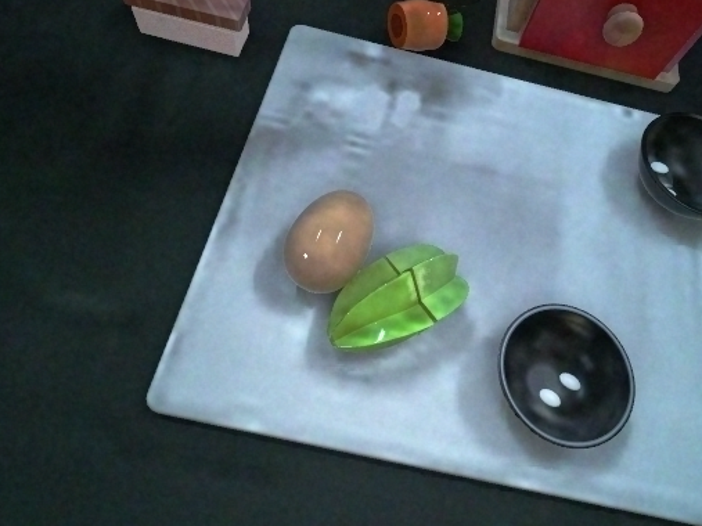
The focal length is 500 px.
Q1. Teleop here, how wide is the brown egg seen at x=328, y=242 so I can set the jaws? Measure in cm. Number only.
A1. 6

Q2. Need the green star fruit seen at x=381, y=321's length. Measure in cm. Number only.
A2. 8

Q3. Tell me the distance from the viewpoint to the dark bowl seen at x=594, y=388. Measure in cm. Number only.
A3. 27

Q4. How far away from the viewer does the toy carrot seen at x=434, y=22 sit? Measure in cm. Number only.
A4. 35

